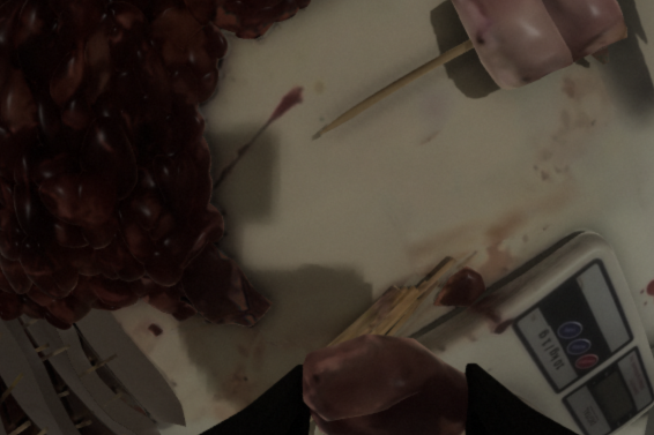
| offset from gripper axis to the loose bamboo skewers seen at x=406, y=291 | 1.1 cm right, then 1.8 cm down |
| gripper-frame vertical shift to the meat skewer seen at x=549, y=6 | 12.3 cm up |
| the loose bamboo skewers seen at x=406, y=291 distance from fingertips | 9.0 cm |
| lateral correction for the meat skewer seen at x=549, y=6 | 6.2 cm right |
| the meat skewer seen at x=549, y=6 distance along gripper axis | 5.9 cm |
